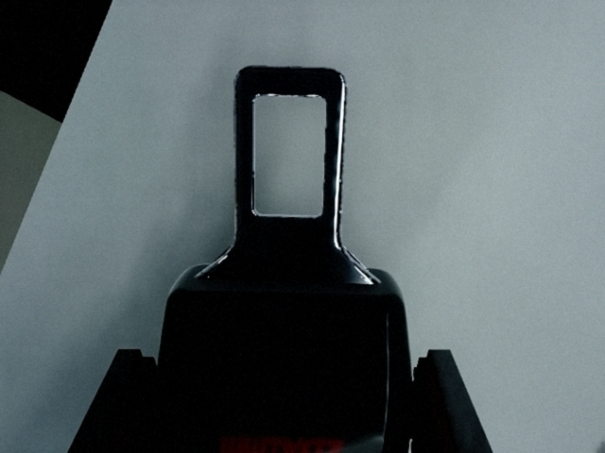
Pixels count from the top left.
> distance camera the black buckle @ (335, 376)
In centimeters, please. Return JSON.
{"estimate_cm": 8.3}
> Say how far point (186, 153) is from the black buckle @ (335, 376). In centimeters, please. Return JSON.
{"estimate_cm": 7.8}
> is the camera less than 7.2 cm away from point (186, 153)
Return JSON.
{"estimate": false}
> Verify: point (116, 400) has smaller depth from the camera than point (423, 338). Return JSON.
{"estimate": true}
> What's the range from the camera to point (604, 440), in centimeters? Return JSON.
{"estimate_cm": 15.2}
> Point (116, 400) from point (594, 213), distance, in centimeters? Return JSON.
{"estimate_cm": 13.4}
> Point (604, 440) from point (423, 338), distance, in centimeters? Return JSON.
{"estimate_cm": 7.1}
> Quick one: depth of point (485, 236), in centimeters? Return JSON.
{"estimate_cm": 13.6}
